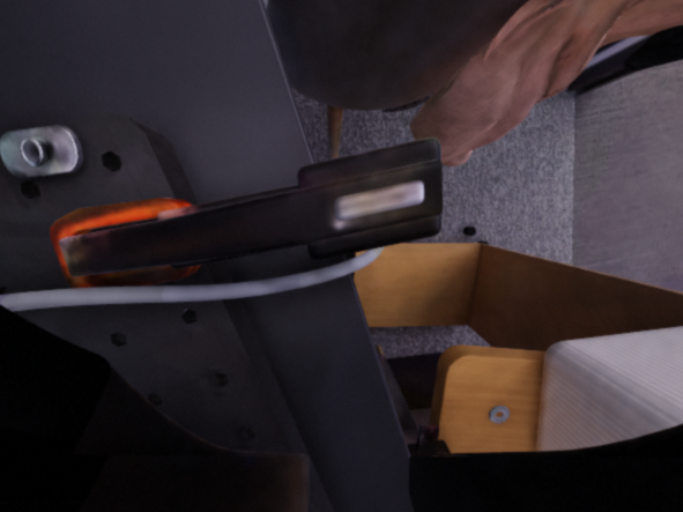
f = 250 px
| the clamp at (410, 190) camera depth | 4.7 centimetres. |
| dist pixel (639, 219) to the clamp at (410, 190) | 138.4 centimetres. |
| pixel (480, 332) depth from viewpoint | 86.3 centimetres. |
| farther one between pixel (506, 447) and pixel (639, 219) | Pixel (639, 219). |
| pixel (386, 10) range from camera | 16.6 centimetres. |
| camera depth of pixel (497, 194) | 88.6 centimetres. |
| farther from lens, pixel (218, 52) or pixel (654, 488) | Pixel (218, 52). |
